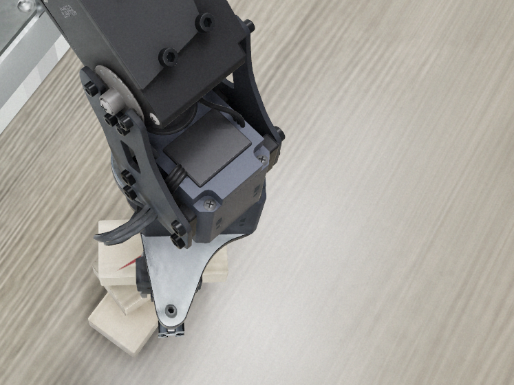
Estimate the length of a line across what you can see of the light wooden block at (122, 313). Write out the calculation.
Real span ≈ 3.1 cm
Opposite edges: (102, 299), (151, 335)
Apparent span = √((151 − 102)² + (335 − 299)²) = 61 px
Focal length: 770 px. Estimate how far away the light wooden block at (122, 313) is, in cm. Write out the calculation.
Depth = focal length × real span / apparent span = 770 × 3.1 / 61 = 39.1 cm
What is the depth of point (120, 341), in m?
0.38
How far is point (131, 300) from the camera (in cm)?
37.4
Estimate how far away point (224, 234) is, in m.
0.31
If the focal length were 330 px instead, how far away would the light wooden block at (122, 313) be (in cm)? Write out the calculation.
Depth = focal length × real span / apparent span = 330 × 3.1 / 61 = 16.8 cm
